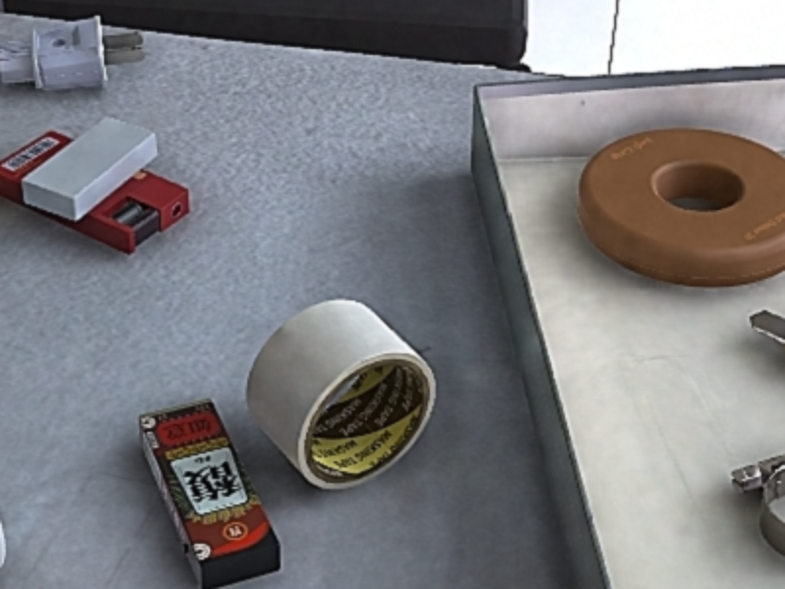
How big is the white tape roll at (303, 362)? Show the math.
Actual span ≈ 5.7 cm
Edge pixels: (276, 330), (402, 456)
Span in pixels = sqrt((402 - 276)^2 + (456 - 330)^2) = 178 px
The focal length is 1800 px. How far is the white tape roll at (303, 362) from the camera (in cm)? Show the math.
Depth = focal length * actual span / span in pixels = 1800 * 5.7 / 178 = 57.6 cm
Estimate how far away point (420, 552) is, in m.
0.53
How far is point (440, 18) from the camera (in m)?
1.06
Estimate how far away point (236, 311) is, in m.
0.62
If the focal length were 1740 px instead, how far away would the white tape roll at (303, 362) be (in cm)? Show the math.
Depth = focal length * actual span / span in pixels = 1740 * 5.7 / 178 = 55.7 cm
